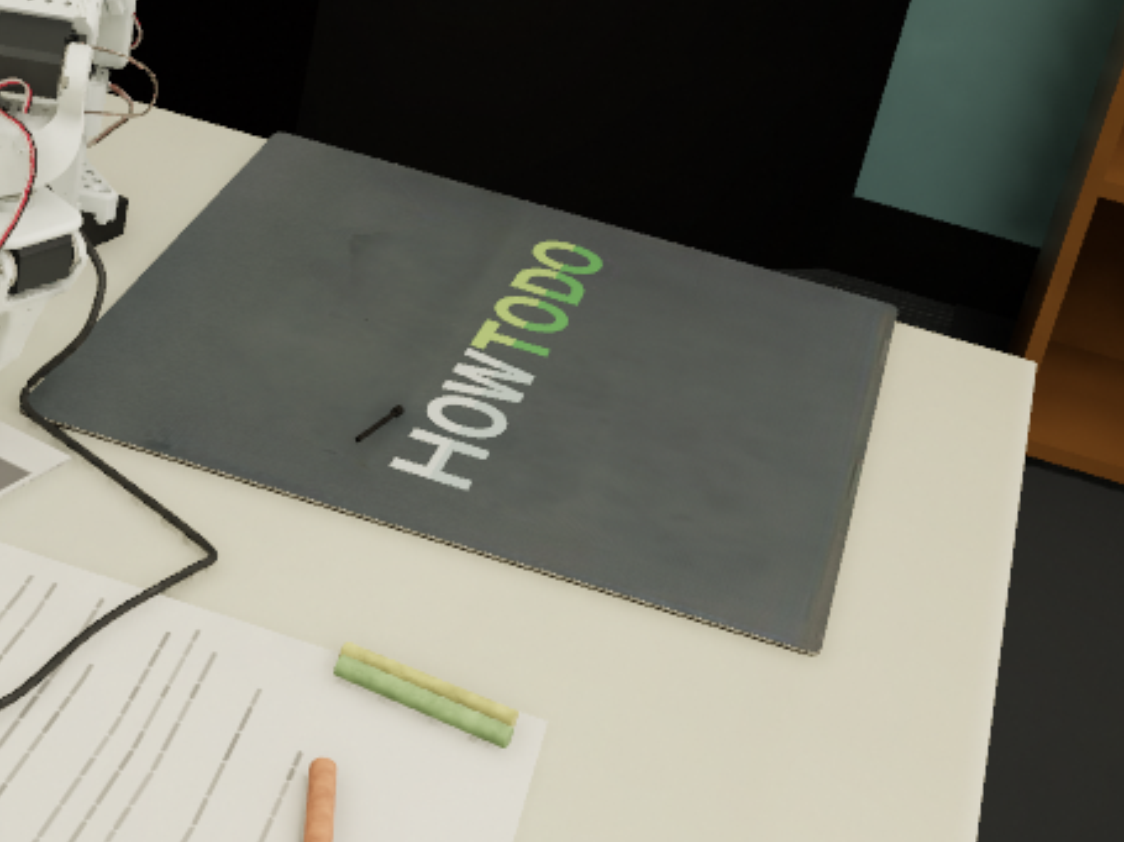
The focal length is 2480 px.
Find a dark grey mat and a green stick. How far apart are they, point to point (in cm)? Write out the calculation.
Dark grey mat: at (581, 383), depth ≈ 132.7 cm
Green stick: at (371, 682), depth ≈ 104.1 cm
Offset in the image plane ≈ 16.2 cm
Depth offset = 132.7 - 104.1 = 28.6 cm
Straight-line distance = √(offset in the image plane² + depth offset²) = √(16.2² + 28.6²) = 32.9 cm
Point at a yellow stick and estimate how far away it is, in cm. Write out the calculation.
Position in the image: (445, 692)
Opposite edges: (341, 647), (516, 719)
Apparent span = √((516 - 341)² + (719 - 647)²) = 189 px
Actual span ≈ 8.1 cm
Depth = focal length × actual span / apparent span = 2480 × 8.1 / 189 = 106.3 cm
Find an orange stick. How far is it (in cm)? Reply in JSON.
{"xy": [314, 823], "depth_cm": 94.5}
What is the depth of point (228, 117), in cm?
283.0
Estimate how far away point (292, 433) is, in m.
1.22
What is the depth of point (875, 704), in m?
1.11
